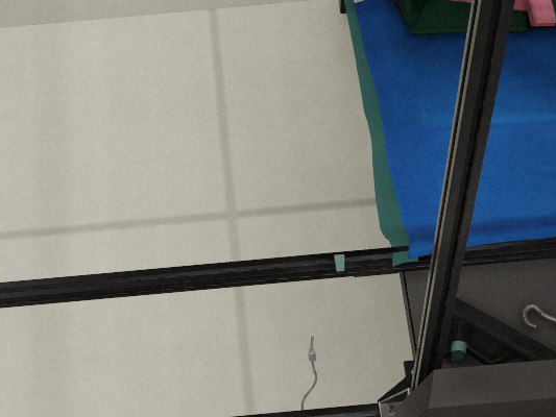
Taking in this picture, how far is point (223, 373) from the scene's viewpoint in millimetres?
2126

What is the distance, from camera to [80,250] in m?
2.251

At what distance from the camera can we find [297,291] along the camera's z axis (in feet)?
7.226

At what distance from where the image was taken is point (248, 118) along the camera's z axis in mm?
2390

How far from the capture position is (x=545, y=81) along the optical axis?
1.503 m

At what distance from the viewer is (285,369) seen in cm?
212.8

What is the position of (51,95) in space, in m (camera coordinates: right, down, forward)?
(-0.410, -0.205, 2.426)

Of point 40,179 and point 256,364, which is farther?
point 40,179

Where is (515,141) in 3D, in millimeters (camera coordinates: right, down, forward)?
(258, -73, 1461)

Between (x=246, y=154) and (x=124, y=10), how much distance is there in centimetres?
40.6

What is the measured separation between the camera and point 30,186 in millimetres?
2322

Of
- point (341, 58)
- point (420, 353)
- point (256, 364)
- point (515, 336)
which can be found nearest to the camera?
point (420, 353)

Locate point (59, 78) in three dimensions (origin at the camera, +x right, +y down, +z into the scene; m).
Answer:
(-0.398, -0.237, 2.446)

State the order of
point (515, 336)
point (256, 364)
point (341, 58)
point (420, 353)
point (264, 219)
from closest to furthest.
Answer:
point (420, 353)
point (515, 336)
point (256, 364)
point (264, 219)
point (341, 58)

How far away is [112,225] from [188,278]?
94.1cm

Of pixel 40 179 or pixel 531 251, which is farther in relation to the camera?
pixel 40 179

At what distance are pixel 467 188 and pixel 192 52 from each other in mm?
1590

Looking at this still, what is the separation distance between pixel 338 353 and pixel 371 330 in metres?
0.068

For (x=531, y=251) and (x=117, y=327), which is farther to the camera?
(x=117, y=327)

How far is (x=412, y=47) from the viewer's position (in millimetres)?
1533

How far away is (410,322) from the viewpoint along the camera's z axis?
4.433 ft

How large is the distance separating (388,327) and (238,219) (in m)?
0.322

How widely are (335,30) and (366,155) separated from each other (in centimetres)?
28.6
